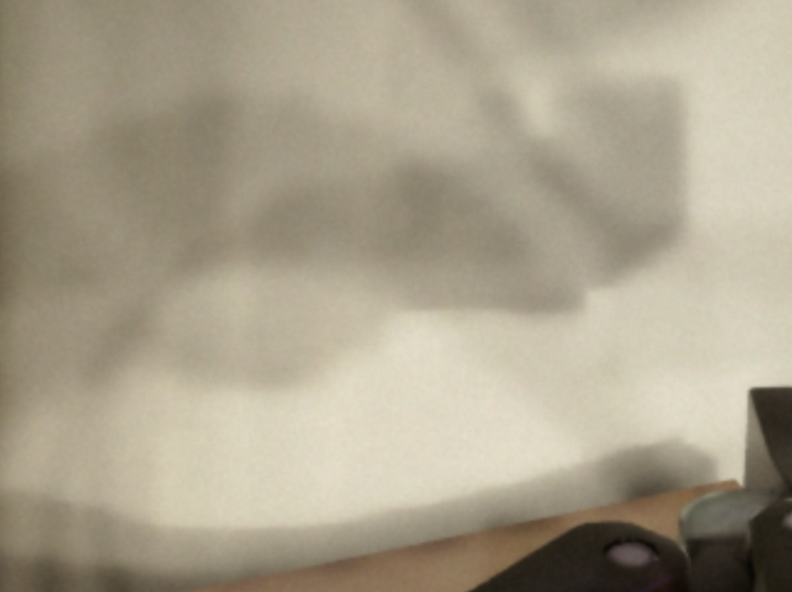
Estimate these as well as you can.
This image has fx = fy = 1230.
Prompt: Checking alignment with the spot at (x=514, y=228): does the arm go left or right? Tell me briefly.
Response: My answer: left.

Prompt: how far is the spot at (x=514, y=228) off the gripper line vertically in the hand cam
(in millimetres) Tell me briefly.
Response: Should be 16mm up.

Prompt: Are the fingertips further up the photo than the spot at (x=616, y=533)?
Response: Yes.

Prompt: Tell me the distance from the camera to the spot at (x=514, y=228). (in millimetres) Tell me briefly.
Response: Approximately 224mm.

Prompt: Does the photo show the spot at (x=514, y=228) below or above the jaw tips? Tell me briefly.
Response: The spot at (x=514, y=228) appears above the jaw tips in the photo.

